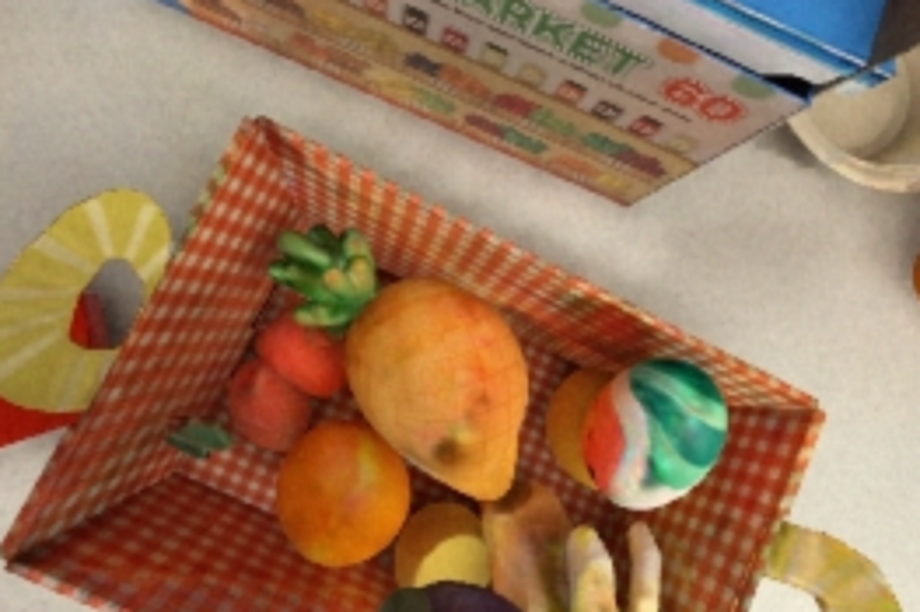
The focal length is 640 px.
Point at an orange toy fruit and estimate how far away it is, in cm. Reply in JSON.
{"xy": [411, 330], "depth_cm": 25.1}
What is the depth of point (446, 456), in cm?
25.3
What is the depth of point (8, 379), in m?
0.211
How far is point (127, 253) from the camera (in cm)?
22.6
